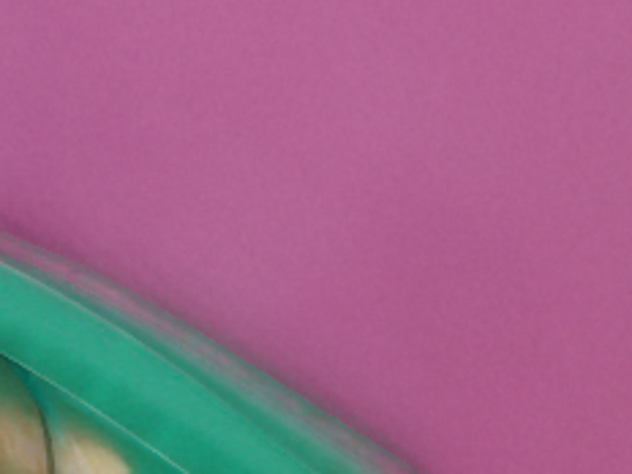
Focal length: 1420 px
Distance of the surface at (200, 371) relative to the surface at (53, 295)? No need to be exact.
2 inches
depth from camera for the surface at (200, 371)
No need to be exact.
16 inches
39 inches — is the surface at (53, 295) closer than that to the camera?
yes
So is the surface at (115, 309) further from the camera than 20 inches, would you say?
no
Estimate the camera's range to the surface at (58, 284). No need to be exact.
17 inches
What's the camera's distance to the surface at (42, 254)? No need to be exact.
17 inches
What's the 3D distance the surface at (328, 453) to the surface at (42, 254)? No need to be exact.
5 inches
What is the depth value of the surface at (77, 309)? No need to be exact.
16 inches
